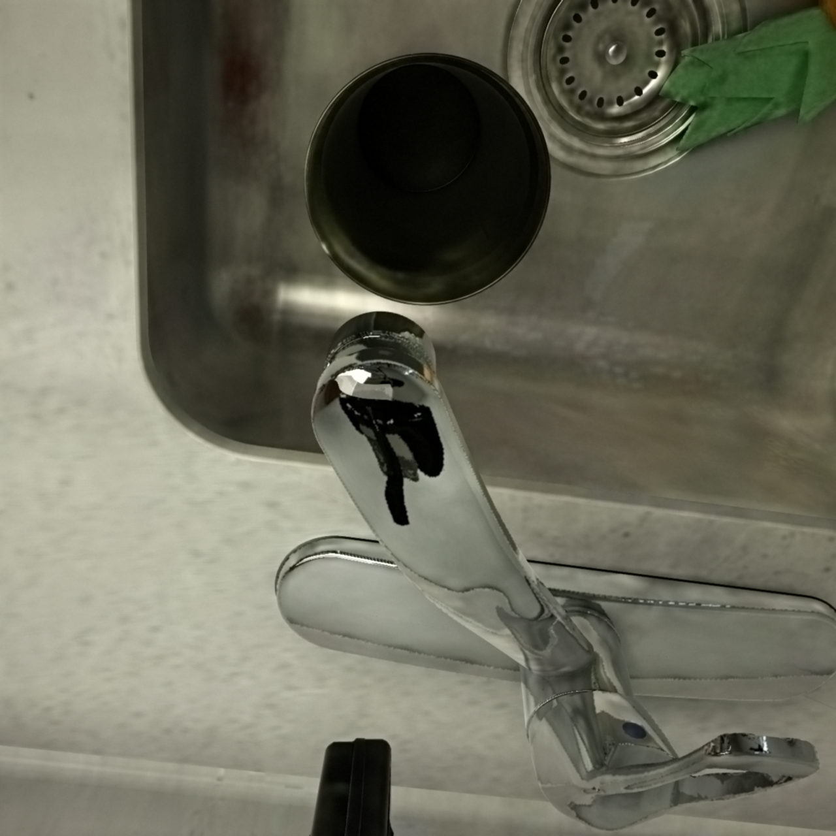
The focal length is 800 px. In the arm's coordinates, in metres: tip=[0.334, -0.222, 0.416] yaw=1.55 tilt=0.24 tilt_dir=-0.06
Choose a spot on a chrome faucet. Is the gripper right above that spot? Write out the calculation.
Chrome faucet: pixel (630, 774)
Where the gripper would land: (405, 246)
Gap right in the image ≈ 0.071 m
Gap up in the image ≈ -0.072 m
Image right, in the arm's axes = (cos(yaw), sin(yaw)) = (cos(1.55), sin(1.55)) = (0.021, 1.000)
Image up, in the arm's axes = (-sin(yaw), cos(yaw)) = (-1.000, 0.021)
Move = gap right × image right + gap up × image up = 0.071 × (0.021, 1.000) + (-0.072) × (-1.000, 0.021) = (0.073, 0.069) m
Target = tip + move = (0.334, -0.222) + (0.073, 0.069) = (0.407, -0.153) m
Distance to move = √(0.073² + 0.069²) = 0.100 m
Lined up (within 0.02 m)? 0.100 ≥ 0.02, so no
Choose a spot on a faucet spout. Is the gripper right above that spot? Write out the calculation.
Faucet spout: pixel (386, 424)
Where the gripper would land: (405, 246)
Gap right in the image ≈ 0.005 m, after correcting for the viewing angle (in raw pixels, the point is left of the landing spot)
Gap up in the image ≈ 0.056 m, after correcting for the viewing angle (in raw pixels, the point is below the landing spot)
Image right, in the arm's axes = (cos(yaw), sin(yaw)) = (cos(1.55), sin(1.55)) = (0.021, 1.000)
Image up, in the arm's axes = (-sin(yaw), cos(yaw)) = (-1.000, 0.021)
Move = gap right × image right + gap up × image up = 0.005 × (0.021, 1.000) + 0.056 × (-1.000, 0.021) = (-0.056, 0.006) m
Target = tip + move = (0.334, -0.222) + (-0.056, 0.006) = (0.278, -0.216) m
Distance to move = √((-0.056)² + 0.006²) = 0.056 m
Lined up (within 0.02 m)? 0.056 ≥ 0.02, so no
